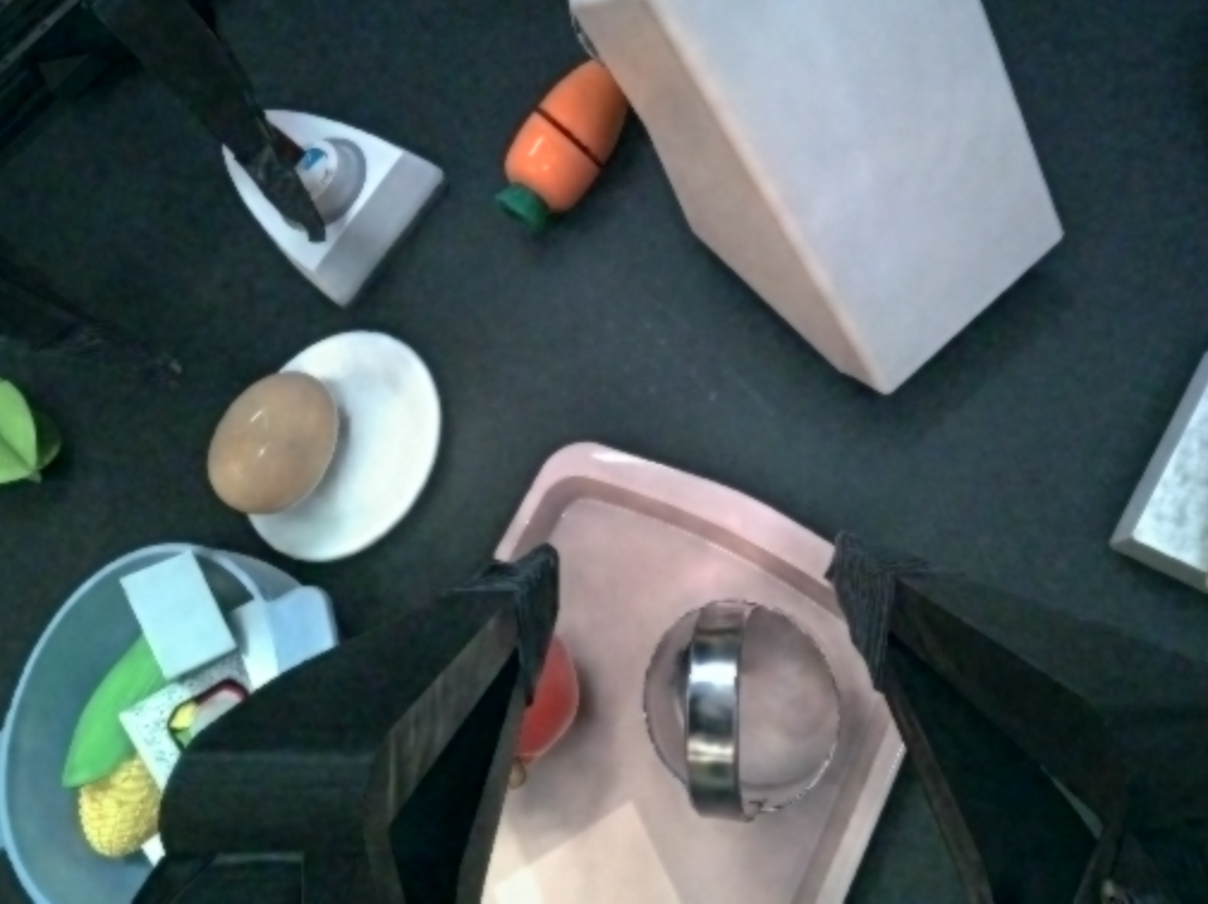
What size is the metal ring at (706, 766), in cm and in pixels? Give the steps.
Real size ≈ 5.7 cm
Edges: (655, 749), (834, 659)
Apparent size = √((834 − 655)² + (749 − 659)²) = 200 px
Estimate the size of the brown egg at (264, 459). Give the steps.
Real size ≈ 5.9 cm
Edges: (239, 511), (308, 374)
Apparent size = √((308 − 239)² + (511 − 374)²) = 153 px
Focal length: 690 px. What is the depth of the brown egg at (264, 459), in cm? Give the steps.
Depth = focal length × real size / apparent size = 690 × 5.9 / 153 = 26.6 cm
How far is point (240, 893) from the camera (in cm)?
6.2
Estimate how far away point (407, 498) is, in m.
0.27
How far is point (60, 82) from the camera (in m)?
0.41
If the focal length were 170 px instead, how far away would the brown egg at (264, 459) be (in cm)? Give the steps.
Depth = focal length × real size / apparent size = 170 × 5.9 / 153 = 6.6 cm
